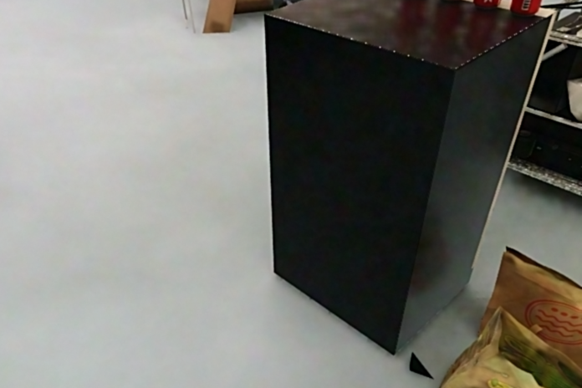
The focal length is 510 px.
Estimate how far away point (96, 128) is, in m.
2.468
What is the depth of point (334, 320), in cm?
152.1
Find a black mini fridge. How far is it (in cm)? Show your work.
Pixel: (371, 216)
Edges: (266, 96), (504, 173)
Span in the image = √((504 - 266)² + (173 - 96)²) = 250 px
True span ≈ 61.8 cm
Depth = focal length × true span / span in the image = 510 × 61.8 / 250 = 126.1 cm
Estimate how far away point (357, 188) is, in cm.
118.6
